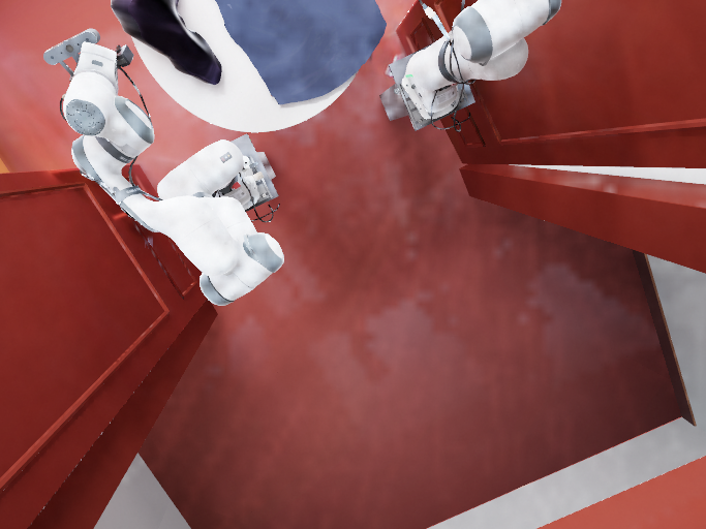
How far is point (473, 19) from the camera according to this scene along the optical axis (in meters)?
0.877

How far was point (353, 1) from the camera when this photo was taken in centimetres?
152.2

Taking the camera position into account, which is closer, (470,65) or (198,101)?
(470,65)

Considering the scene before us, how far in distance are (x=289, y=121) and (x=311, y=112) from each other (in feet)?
0.270

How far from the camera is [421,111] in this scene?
1584mm

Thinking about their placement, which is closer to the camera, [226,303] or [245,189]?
[226,303]

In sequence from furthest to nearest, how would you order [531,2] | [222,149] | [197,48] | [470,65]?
[197,48] > [222,149] > [470,65] > [531,2]

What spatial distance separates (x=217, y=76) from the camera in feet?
4.993

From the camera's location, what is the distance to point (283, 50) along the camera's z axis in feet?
5.058

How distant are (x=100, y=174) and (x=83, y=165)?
0.119ft

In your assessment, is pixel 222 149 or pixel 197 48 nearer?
pixel 222 149

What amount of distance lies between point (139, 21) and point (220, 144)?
519 mm

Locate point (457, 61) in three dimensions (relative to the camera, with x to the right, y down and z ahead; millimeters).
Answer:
(244, -475, 1076)

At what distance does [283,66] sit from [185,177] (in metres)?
0.592

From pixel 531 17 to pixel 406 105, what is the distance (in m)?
0.736

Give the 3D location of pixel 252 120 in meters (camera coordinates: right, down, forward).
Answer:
(-0.348, -0.501, 1.593)

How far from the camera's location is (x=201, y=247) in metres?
0.985

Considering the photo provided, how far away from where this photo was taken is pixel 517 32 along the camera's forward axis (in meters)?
0.894

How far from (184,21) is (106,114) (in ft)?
2.585

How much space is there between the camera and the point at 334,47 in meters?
1.552

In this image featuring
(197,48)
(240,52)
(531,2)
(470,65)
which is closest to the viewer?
(531,2)

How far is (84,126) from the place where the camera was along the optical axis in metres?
0.892

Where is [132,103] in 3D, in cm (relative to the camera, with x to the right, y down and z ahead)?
(-47.2, -34.5, 98.1)
